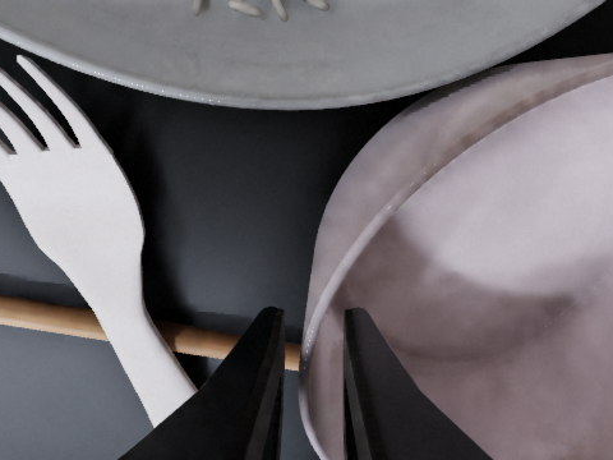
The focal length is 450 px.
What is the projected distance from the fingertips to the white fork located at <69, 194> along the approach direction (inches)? 0.7 inches.
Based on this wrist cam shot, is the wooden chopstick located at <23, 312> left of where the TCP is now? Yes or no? Yes.
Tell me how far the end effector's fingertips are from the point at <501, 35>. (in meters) 0.069 meters.
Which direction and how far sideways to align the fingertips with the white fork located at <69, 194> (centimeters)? 5.2 centimeters to the left.
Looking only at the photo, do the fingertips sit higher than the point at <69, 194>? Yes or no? No.
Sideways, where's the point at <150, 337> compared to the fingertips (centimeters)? 4.1 centimeters to the left.
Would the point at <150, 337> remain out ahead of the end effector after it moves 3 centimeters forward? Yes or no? No.
